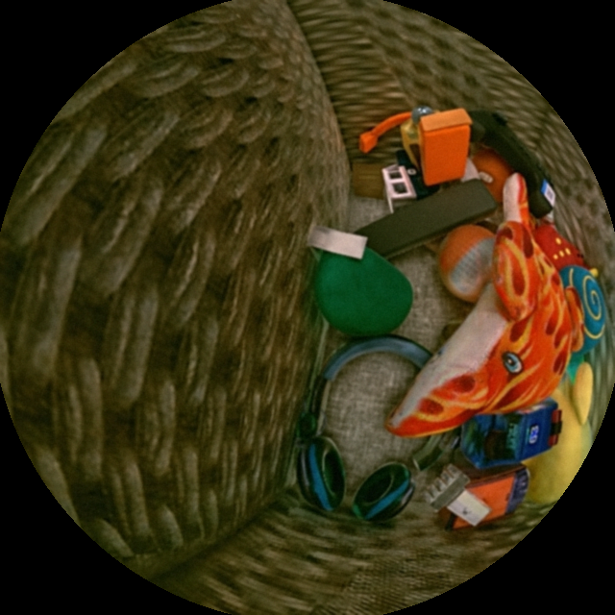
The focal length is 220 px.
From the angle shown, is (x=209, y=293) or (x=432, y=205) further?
(x=432, y=205)

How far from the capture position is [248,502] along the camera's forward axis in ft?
0.34

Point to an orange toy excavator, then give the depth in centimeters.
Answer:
(444, 160), 15.4 centimeters

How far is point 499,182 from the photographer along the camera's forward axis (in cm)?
17.5

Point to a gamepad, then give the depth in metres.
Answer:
[479,135], 0.137 metres

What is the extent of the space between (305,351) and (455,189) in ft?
0.73

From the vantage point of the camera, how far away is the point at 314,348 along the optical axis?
19.8 cm

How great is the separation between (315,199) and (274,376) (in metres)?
0.14

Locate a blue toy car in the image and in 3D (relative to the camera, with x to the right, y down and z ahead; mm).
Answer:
[516, 428], at (145, 84, 84)

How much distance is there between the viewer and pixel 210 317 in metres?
0.08

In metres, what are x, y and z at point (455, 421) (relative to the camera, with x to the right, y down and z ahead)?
(0.086, 0.066, 0.094)

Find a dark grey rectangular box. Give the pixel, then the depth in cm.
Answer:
(429,219), 18.7 cm

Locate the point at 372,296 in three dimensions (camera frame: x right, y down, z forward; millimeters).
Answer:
(49, -8, 159)

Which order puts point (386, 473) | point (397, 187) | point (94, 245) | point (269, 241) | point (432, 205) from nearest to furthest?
point (94, 245), point (269, 241), point (386, 473), point (432, 205), point (397, 187)

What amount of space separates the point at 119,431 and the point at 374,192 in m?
0.34

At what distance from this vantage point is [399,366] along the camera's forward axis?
198mm

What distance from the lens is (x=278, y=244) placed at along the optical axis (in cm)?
12.3

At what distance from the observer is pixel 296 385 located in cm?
16.6

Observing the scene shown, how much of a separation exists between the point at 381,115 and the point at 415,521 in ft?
1.53

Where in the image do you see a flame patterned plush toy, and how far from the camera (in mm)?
(516, 348), 86 mm

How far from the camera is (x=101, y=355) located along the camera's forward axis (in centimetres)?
4.0

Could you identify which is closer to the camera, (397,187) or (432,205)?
(432,205)
